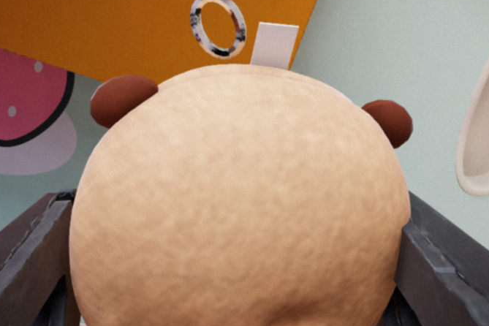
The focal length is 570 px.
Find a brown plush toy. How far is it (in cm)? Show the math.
Location: (174, 272)
Opposite edges: (74, 198), (409, 198)
Apparent size = 409 − 74 = 335 px
Physical size ≈ 4.4 cm
Distance = focal length × physical size / apparent size = 570 × 4.4 / 335 = 7.5 cm
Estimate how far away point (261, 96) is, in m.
0.07
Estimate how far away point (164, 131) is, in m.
0.07
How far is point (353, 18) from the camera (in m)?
0.27
